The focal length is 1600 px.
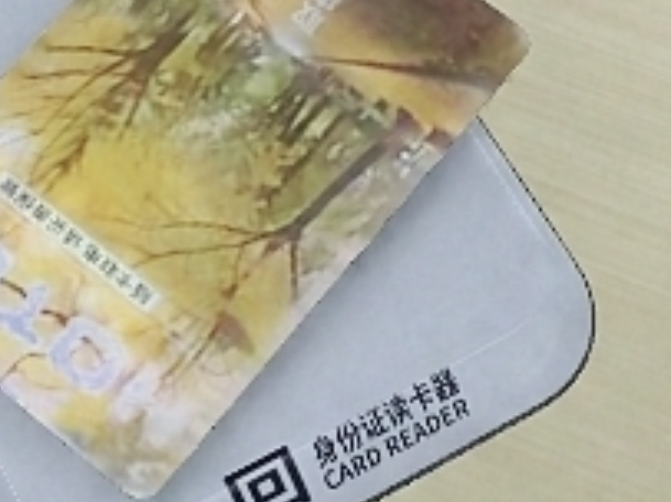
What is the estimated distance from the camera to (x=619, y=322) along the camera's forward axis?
37.8cm

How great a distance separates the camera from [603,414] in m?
0.370

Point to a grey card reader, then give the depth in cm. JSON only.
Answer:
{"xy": [289, 464], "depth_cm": 21.1}

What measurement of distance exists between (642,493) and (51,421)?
0.634 feet

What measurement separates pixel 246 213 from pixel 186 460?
35 millimetres

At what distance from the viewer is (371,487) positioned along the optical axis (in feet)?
0.709

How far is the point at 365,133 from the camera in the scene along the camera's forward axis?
8.77 inches

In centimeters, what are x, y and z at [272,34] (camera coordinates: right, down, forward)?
(-0.9, -3.0, 22.6)

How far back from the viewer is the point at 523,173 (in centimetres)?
38.7

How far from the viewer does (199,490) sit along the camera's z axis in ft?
0.682

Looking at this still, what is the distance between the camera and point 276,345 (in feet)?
0.697

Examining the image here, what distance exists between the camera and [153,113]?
0.221m

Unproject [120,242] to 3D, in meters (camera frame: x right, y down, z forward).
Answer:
(-0.029, -0.001, 0.214)
